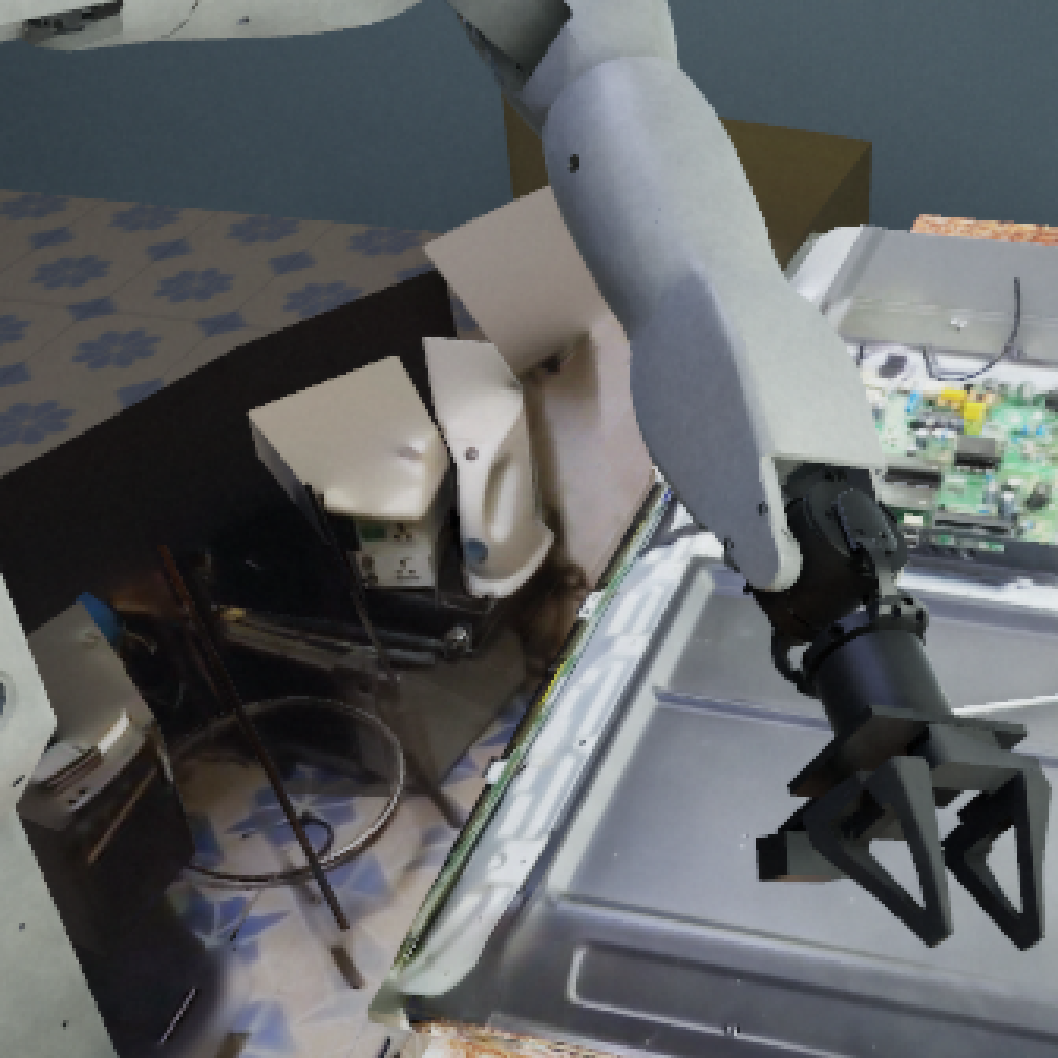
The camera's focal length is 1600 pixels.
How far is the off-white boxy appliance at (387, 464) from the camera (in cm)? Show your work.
Actual size ≈ 23.6 cm
Endpoints: (293, 501), (443, 443)
Size in pixels = √((443 - 293)² + (501 - 443)²) = 161 px
Distance from the camera = focal length × actual size / size in pixels = 1600 × 23.6 / 161 = 234.5 cm
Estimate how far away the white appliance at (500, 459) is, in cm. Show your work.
Actual size ≈ 11.5 cm
Endpoints: (456, 468), (528, 454)
Size in pixels = √((528 - 456)² + (468 - 454)²) = 73 px
Distance from the camera = focal length × actual size / size in pixels = 1600 × 11.5 / 73 = 252.1 cm
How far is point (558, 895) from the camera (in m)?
0.914
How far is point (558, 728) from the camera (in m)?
1.031
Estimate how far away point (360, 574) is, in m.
2.453
